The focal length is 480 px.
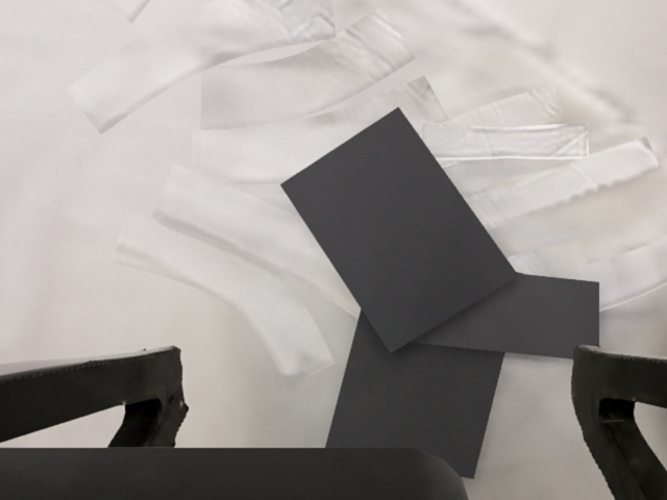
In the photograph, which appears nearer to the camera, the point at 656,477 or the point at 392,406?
the point at 656,477

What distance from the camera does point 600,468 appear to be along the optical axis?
3.62 inches

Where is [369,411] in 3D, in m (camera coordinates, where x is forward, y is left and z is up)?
(0.226, -0.017, -0.076)

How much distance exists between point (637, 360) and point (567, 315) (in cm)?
15.4

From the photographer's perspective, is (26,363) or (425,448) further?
(425,448)

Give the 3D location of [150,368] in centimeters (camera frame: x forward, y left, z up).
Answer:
(9.2, 3.4, -2.2)

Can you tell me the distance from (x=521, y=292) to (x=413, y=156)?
0.083 meters

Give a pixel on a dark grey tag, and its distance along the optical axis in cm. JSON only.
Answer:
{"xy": [417, 265], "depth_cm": 22.5}

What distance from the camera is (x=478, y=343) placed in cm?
22.4

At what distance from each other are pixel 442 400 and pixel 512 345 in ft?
0.138

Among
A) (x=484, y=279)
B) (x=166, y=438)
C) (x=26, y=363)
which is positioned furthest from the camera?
(x=484, y=279)

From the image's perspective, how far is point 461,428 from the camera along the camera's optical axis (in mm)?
224

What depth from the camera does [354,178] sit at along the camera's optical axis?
0.761 ft

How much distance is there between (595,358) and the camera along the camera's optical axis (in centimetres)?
9.4

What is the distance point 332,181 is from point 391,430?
4.78 inches

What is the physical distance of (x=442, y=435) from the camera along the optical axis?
224 millimetres

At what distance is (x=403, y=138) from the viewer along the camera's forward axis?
0.762 ft

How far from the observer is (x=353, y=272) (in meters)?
0.227
